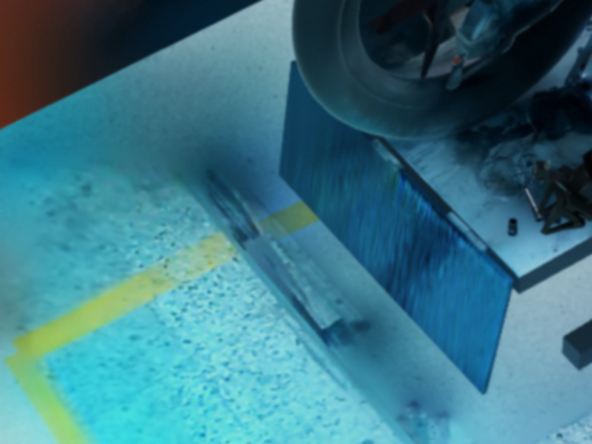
<question>Need depth of pixel 554,110 from the camera. (in meters)</question>
<answer>3.52</answer>
<question>So how far away from us is the dark rag near 544,117 in this picture in meters?</question>
<answer>3.51</answer>
<question>depth of pixel 556,196
(in meters)</question>
<answer>3.24</answer>
<question>Please give distance of pixel 550,220 from the dark rag near 544,117. (in meters)</question>
<answer>0.33</answer>
